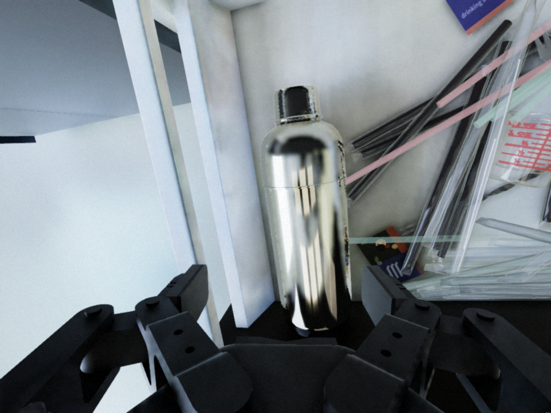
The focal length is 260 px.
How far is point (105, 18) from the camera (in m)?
0.190
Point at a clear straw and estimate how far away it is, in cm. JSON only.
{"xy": [474, 199], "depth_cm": 22.2}
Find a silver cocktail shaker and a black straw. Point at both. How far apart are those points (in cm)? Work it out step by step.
Silver cocktail shaker: at (315, 165), depth ≈ 19.8 cm
Black straw: at (481, 49), depth ≈ 20.5 cm
Offset in the image plane ≈ 15.9 cm
Depth offset = 20.5 - 19.8 = 0.7 cm
Distance = sqrt(offset in the image plane^2 + depth offset^2) = sqrt(15.9^2 + 0.7^2) = 15.9 cm
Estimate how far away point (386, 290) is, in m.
0.110
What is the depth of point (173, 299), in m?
0.106
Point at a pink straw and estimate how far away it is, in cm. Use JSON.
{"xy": [466, 86], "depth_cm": 20.8}
